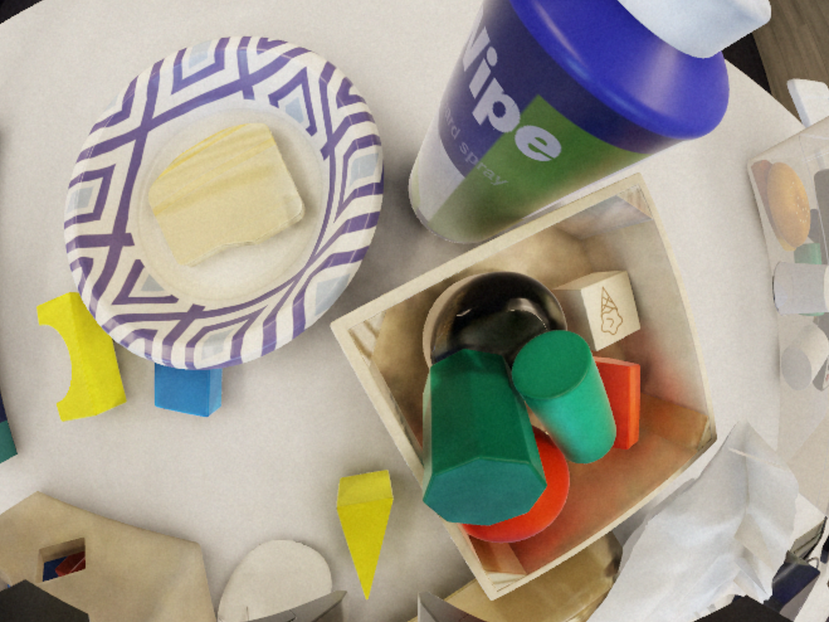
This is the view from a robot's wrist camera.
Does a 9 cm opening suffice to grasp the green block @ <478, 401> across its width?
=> Yes.
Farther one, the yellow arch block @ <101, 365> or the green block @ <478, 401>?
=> The yellow arch block.
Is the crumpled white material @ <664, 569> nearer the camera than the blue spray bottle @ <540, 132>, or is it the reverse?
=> The blue spray bottle.
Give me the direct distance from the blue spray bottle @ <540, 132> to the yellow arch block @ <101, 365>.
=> Around 20.2 cm.
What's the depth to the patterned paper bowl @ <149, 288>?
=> Around 15.1 cm.
